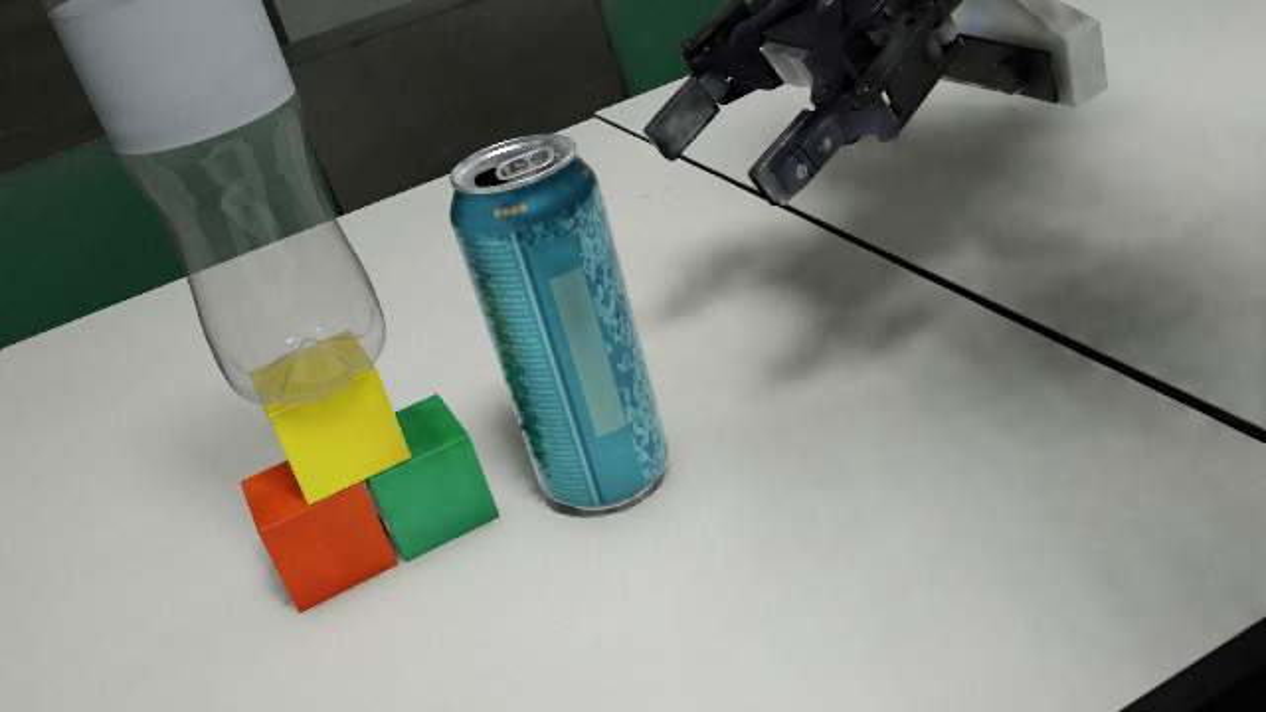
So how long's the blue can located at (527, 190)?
17.0 centimeters.

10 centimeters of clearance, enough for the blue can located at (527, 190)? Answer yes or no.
Yes.

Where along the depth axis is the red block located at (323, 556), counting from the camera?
52.1 centimeters.

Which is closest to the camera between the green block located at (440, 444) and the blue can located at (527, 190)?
The blue can.

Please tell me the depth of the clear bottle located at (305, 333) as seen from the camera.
46.6 centimeters.

